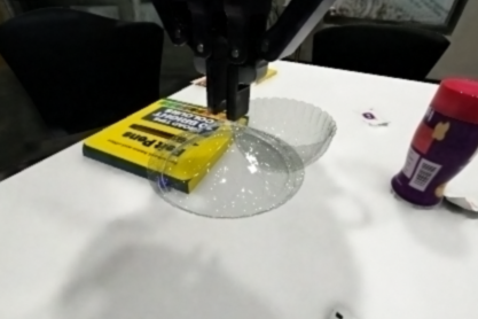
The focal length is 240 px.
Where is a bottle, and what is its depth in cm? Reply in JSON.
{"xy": [448, 148], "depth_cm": 21.1}
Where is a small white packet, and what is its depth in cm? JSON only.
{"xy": [476, 201], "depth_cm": 26.0}
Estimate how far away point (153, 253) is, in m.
0.202
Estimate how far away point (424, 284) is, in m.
0.188
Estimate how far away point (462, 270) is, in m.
0.198
